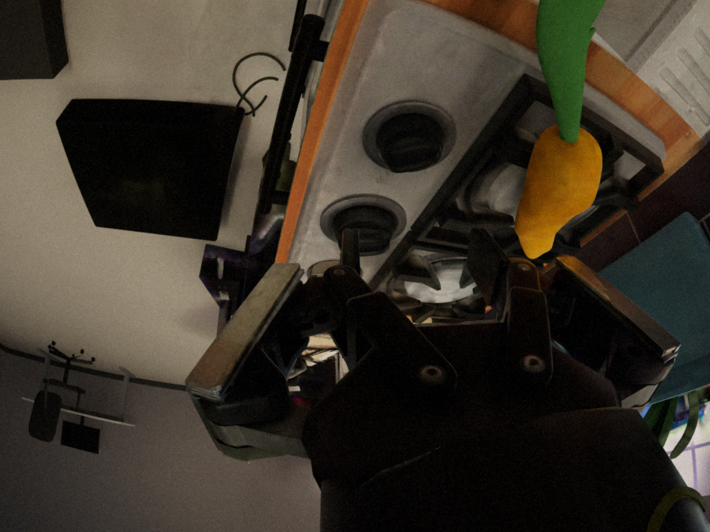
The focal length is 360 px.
1. How far does the stove knob at [423, 133] lie from the point of view of this shot?
Approx. 16.2 cm
2. Work out which of pixel [210, 256] and pixel [629, 521] is closer to the camera.
Pixel [629, 521]
3. Along the viewing direction, how far away is pixel [659, 285]?
Approx. 19.0 cm
4. distance the toy carrot at [554, 182] and pixel [260, 100]
Approx. 80.6 cm
5. What depth does the camera see the toy carrot at [554, 182] at?
Approx. 13.5 cm
6. How far back from the lens is pixel [560, 331]?
Approx. 12.3 cm
7. Give me the range from the camera to pixel [255, 396].
Approx. 7.5 cm
8. Report the point-to-point distance between the stove knob at [423, 133] and pixel [437, 173].
Approx. 4.5 cm
